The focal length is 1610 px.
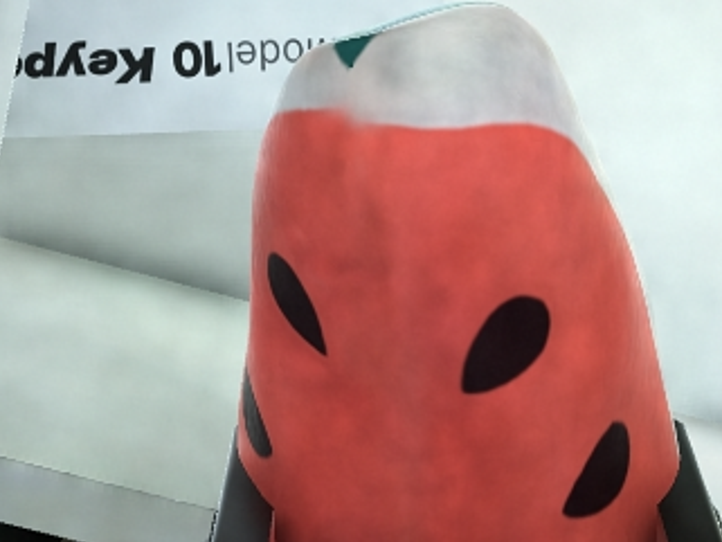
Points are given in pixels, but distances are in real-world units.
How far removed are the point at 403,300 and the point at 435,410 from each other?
0.042 feet

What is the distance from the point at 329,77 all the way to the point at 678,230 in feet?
0.716

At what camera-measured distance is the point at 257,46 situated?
0.340 m

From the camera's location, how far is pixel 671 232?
35.6 centimetres

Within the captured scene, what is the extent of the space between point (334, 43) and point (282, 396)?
4.1 centimetres

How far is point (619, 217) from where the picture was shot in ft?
0.567

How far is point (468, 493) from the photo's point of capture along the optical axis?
16.4 centimetres

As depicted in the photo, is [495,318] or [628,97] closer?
[495,318]

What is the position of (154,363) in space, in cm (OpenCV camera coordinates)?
(-4.1, 1.9, 32.5)

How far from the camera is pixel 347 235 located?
15.3 centimetres

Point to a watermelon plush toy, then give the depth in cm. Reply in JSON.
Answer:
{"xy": [457, 217], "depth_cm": 15.0}

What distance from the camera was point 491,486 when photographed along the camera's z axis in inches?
6.42

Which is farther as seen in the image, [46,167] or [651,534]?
[46,167]

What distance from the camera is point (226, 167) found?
1.160 ft

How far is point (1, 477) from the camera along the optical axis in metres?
0.279

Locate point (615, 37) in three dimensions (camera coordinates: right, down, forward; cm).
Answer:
(5.4, -4.9, 34.0)

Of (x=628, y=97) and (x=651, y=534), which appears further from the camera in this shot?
(x=628, y=97)
